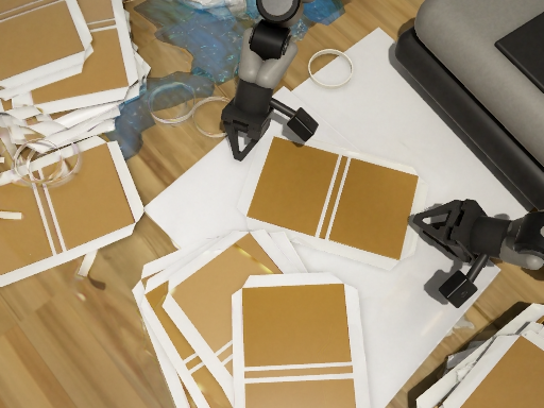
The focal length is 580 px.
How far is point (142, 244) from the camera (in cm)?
92.4
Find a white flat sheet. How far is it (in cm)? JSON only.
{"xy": [285, 243], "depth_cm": 91.6}
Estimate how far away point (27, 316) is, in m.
0.877
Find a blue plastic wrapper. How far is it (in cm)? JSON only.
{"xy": [132, 117], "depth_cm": 100.7}
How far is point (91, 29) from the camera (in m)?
1.000
